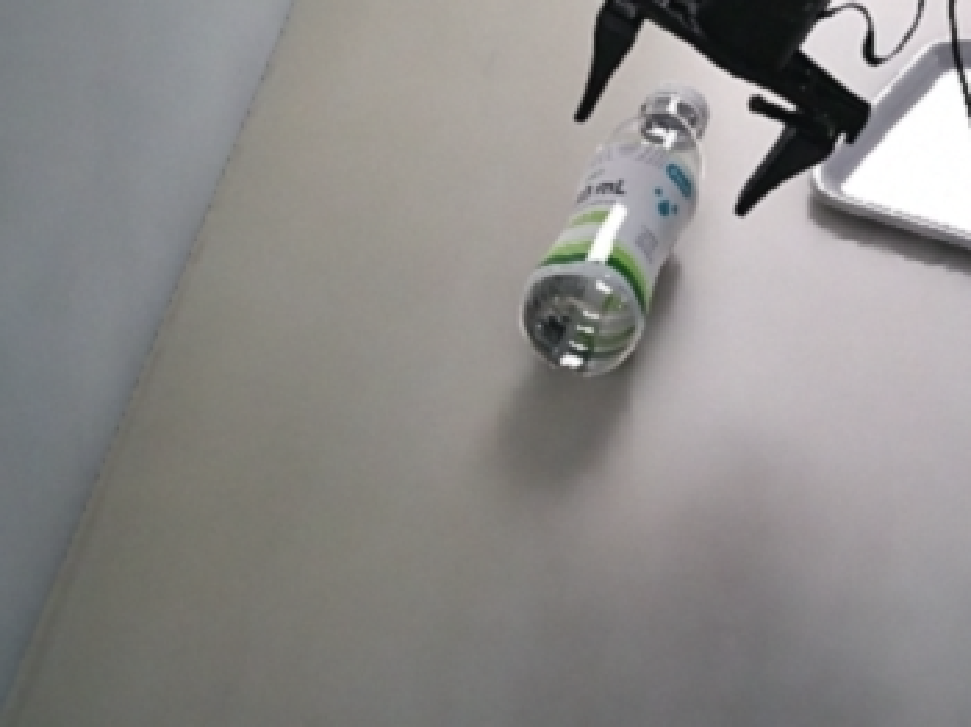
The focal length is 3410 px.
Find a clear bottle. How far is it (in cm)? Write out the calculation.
Pixel: (570, 306)
Edges: (571, 209), (668, 257)
Size in pixels = √((668 - 571)² + (257 - 209)²) = 108 px
True size ≈ 6.2 cm
Distance = focal length · true size / size in pixels = 3410 · 6.2 / 108 = 195.8 cm
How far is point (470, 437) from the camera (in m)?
1.861
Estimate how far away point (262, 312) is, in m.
1.962
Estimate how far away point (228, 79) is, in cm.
208.5
